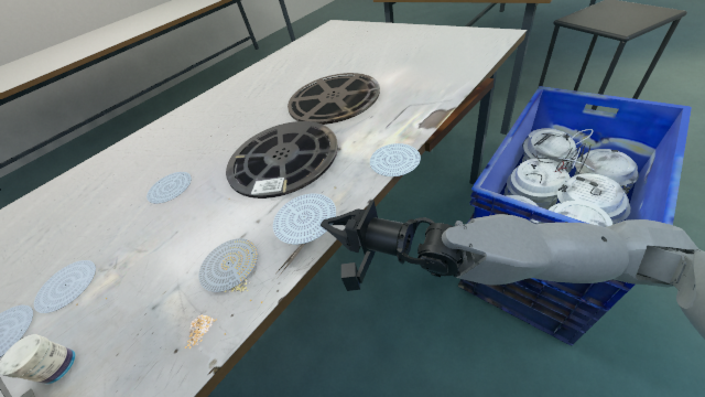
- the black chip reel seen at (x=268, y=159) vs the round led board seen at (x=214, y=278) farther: the black chip reel
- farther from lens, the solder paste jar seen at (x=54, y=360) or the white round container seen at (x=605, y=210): the white round container
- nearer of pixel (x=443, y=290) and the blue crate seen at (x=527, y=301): the blue crate seen at (x=527, y=301)
